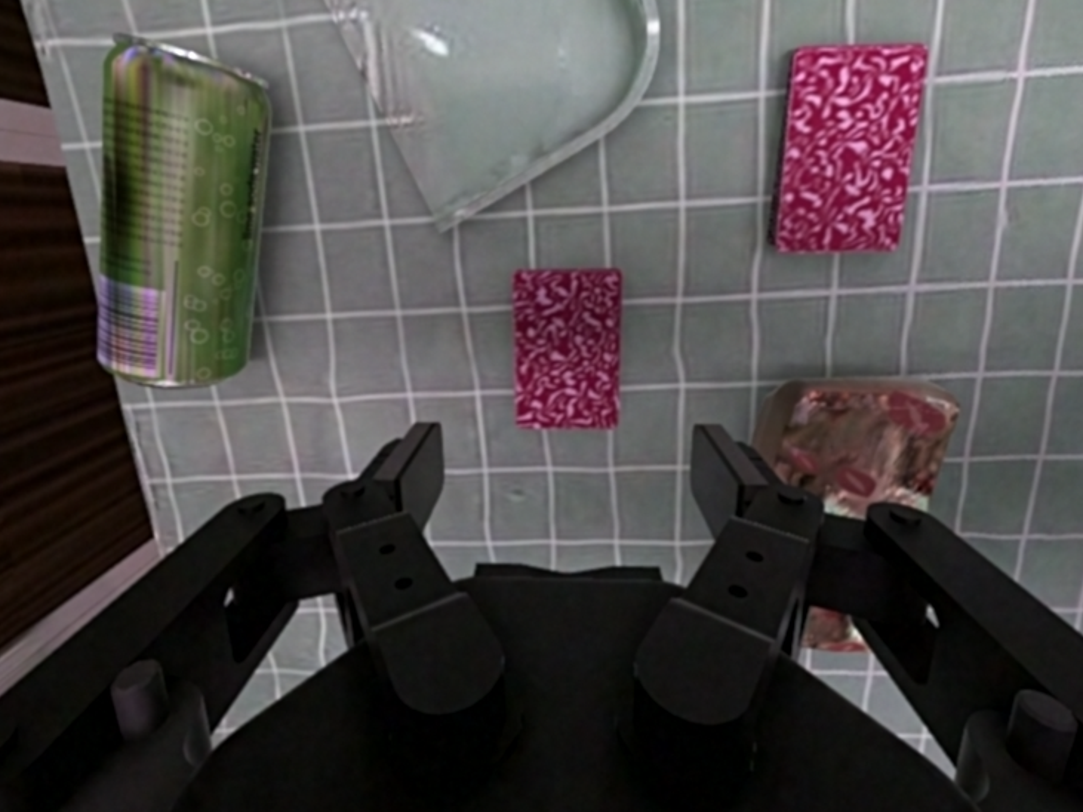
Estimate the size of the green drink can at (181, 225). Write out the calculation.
Real size ≈ 14.2 cm
Endpoints: (174, 388), (189, 50)
Size in the image = sqrt((189 - 174)^2 + (388 - 50)^2) = 338 px
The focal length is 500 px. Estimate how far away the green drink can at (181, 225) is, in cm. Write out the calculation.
Depth = focal length * real size / size in the image = 500 * 14.2 / 338 = 21.0 cm
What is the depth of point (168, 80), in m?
0.195
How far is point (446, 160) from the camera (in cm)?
24.8
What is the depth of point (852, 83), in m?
0.222
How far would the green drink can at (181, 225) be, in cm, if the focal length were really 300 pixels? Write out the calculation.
Depth = focal length * real size / size in the image = 300 * 14.2 / 338 = 12.6 cm
